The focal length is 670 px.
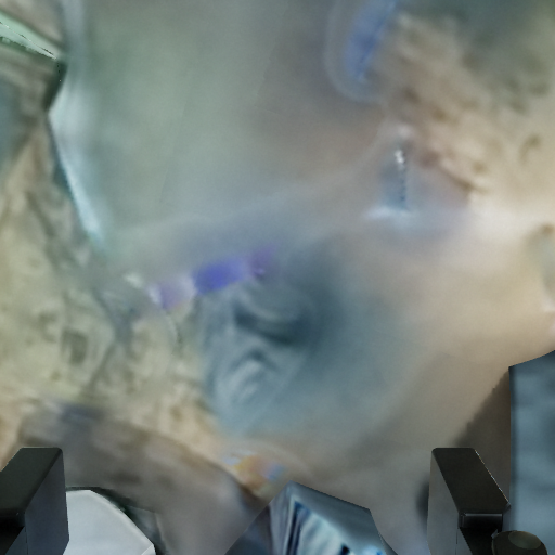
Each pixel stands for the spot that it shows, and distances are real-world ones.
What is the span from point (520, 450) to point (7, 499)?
0.192 m

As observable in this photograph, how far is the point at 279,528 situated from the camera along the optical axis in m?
0.268

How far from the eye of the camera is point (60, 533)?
111mm

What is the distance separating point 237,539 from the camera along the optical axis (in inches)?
11.46

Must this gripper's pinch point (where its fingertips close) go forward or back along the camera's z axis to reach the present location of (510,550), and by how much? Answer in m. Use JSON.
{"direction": "back", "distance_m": 0.026}

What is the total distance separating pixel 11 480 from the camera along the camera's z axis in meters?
0.102

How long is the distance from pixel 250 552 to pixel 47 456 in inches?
7.42

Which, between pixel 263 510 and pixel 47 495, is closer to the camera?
pixel 47 495

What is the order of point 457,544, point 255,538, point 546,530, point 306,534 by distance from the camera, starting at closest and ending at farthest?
point 457,544 < point 546,530 < point 306,534 < point 255,538

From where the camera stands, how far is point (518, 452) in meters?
0.238

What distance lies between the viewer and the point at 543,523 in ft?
0.710

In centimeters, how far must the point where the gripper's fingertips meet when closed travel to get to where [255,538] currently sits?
18.0

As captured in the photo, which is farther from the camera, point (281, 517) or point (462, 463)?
point (281, 517)

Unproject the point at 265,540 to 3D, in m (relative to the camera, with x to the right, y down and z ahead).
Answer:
(-0.005, 0.107, 0.272)

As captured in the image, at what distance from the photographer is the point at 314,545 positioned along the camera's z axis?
0.249 meters

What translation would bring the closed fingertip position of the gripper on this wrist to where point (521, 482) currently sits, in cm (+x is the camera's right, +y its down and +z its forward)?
(8.9, 3.3, 11.5)

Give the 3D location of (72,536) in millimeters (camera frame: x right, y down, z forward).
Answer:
(-79, 100, 258)

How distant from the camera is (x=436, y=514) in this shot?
109 millimetres

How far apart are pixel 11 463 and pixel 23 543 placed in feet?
0.053

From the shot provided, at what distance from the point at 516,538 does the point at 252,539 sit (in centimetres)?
21.0

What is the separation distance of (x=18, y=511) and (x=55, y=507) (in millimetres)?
15

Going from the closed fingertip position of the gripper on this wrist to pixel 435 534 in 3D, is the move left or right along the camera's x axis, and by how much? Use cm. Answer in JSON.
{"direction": "right", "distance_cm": 3.1}

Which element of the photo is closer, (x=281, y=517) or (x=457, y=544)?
(x=457, y=544)

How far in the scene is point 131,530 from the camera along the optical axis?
0.262 meters

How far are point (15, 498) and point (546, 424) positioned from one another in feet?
0.656

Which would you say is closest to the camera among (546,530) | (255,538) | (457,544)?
(457,544)

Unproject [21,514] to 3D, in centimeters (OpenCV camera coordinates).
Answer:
(-3.6, 3.4, 9.5)
